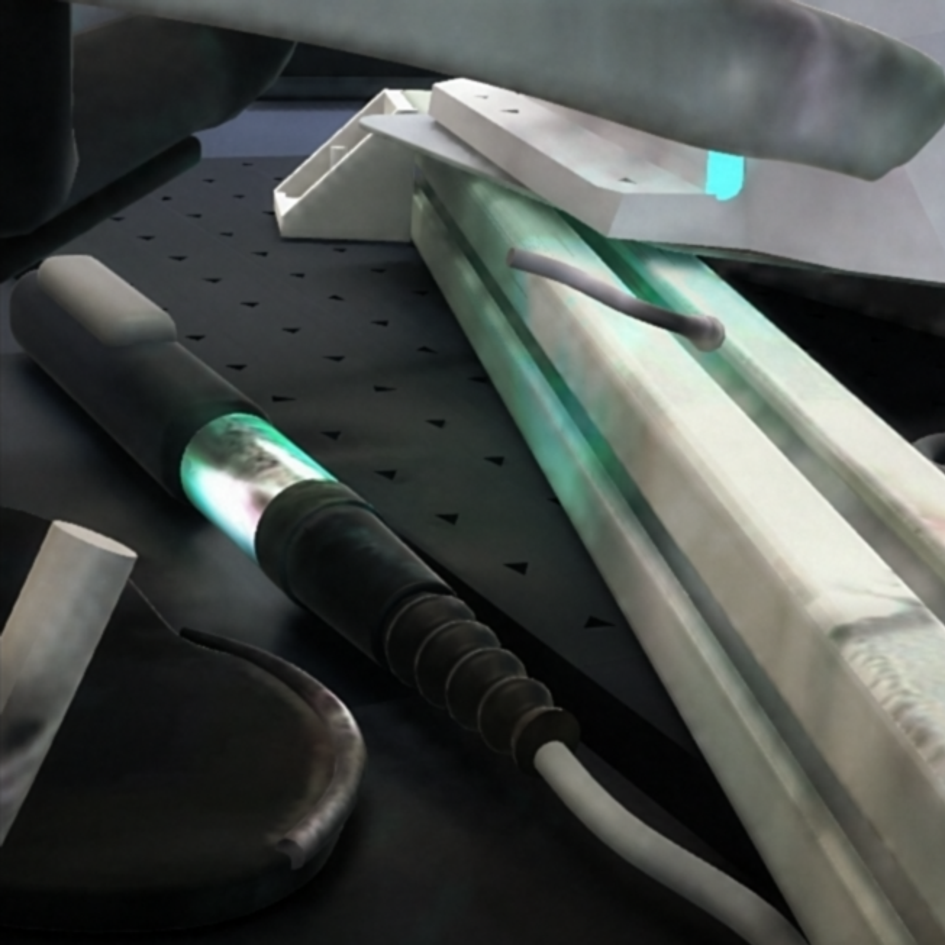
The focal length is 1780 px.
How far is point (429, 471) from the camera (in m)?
0.361
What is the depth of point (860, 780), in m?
0.198
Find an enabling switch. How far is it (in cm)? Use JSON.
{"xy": [160, 386], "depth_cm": 36.5}
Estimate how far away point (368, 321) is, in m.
0.463
